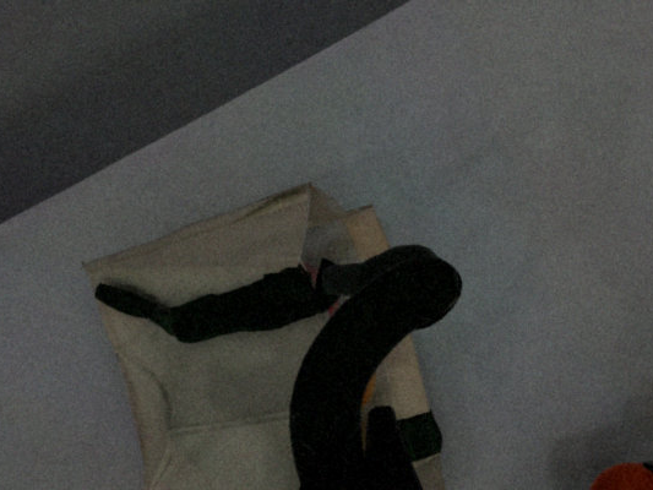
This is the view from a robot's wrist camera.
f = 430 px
Q1. what is the distance from camera to the spot at pixel (219, 265) minus the distance to the spot at pixel (354, 453)
A) 372 millimetres B) 175 millimetres
A1. B

Q2. If you measured from the camera, would the spot at pixel (226, 386) or the spot at pixel (386, 294) be closer?
A) the spot at pixel (386, 294) B) the spot at pixel (226, 386)
A2. A

Q3. Need to know the nearer one: the spot at pixel (306, 330) or the spot at pixel (343, 369).
A) the spot at pixel (343, 369) B) the spot at pixel (306, 330)
A3. A

Q4. Camera distance of the spot at pixel (314, 275)?
A) 242 millimetres B) 369 millimetres
A4. B

